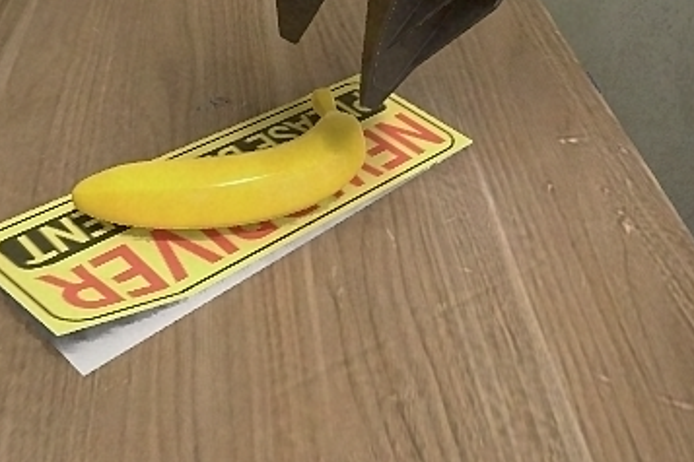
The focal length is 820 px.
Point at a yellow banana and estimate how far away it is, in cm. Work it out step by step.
Position in the image: (308, 158)
Edge pixels: (116, 223), (361, 129)
Span in the image = sqrt((361 - 116)**2 + (223 - 129)**2) = 262 px
Actual span ~ 13.5 cm
Distance from the camera = focal length * actual span / span in the image = 820 * 13.5 / 262 = 42.3 cm
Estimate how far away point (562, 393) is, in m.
0.366
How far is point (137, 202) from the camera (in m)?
0.392
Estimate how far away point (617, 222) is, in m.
0.464
